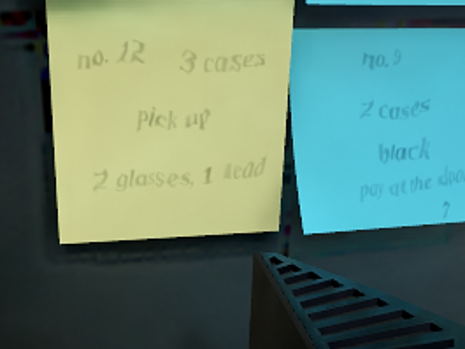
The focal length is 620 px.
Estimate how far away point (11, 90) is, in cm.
19.1
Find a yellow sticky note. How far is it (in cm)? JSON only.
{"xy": [150, 134], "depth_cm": 19.8}
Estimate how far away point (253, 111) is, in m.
0.20
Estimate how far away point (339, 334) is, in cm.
8.6
